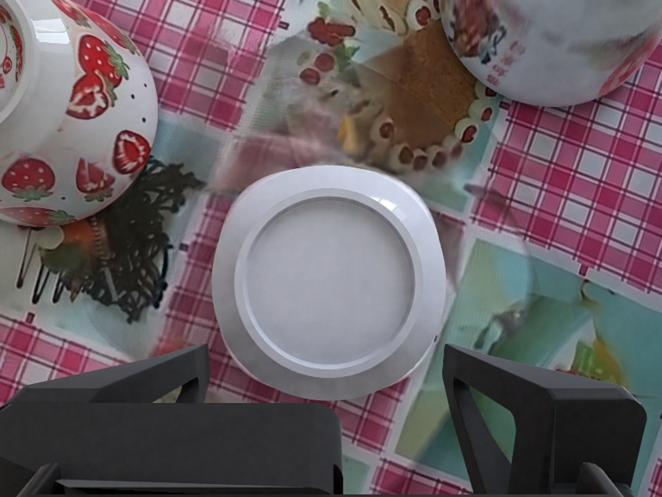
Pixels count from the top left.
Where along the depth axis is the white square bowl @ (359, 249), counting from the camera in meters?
0.167

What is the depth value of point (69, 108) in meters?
0.180

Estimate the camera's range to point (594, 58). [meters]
0.202

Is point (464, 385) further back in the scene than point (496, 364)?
yes

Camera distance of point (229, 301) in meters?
0.168

